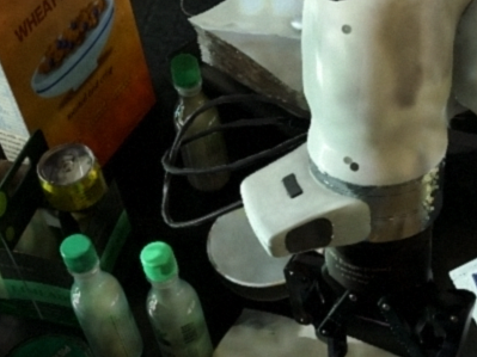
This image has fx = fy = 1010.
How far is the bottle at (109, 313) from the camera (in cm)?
89.6
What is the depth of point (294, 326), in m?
0.977
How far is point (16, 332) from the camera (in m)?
1.003
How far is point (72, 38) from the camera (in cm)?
100.1
